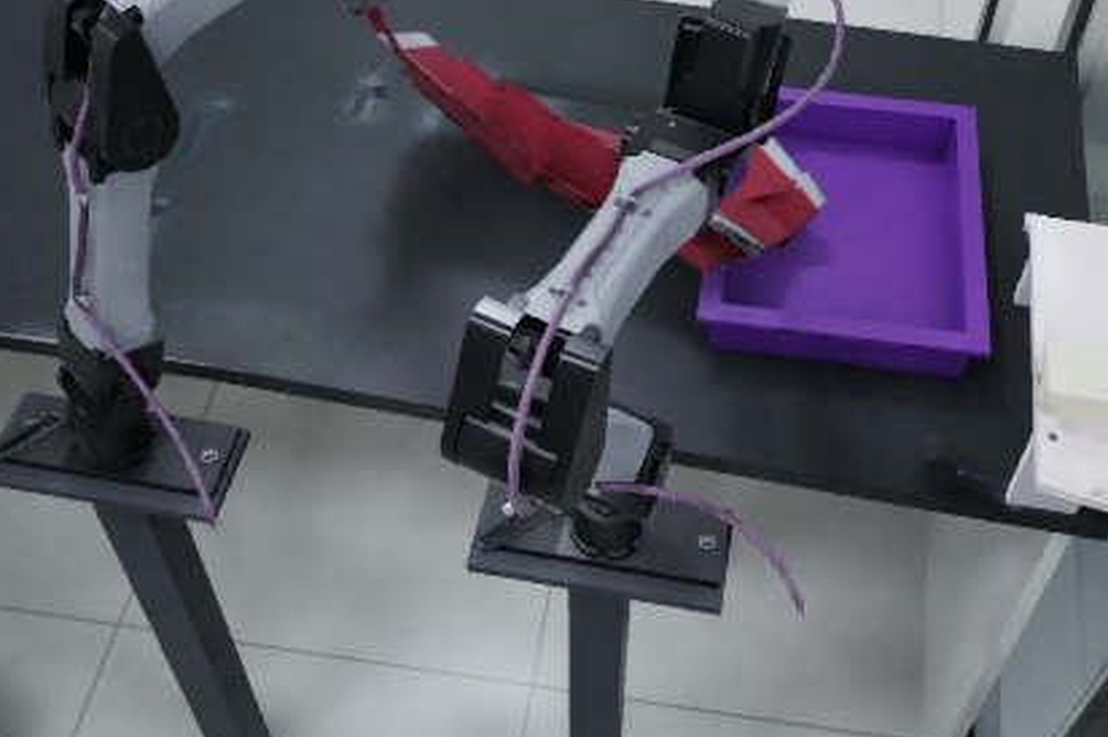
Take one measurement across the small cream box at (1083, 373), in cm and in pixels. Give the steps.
Real size ≈ 6.7 cm
Edges: (1077, 418), (1088, 344)
Size in the image = √((1088 − 1077)² + (418 − 344)²) = 75 px
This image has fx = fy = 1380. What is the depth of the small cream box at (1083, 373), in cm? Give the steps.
Depth = focal length × real size / size in the image = 1380 × 6.7 / 75 = 123.3 cm
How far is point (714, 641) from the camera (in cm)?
196.1
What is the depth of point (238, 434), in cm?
128.3
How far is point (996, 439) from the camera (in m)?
1.32
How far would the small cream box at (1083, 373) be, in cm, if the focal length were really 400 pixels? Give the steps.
Depth = focal length × real size / size in the image = 400 × 6.7 / 75 = 35.7 cm
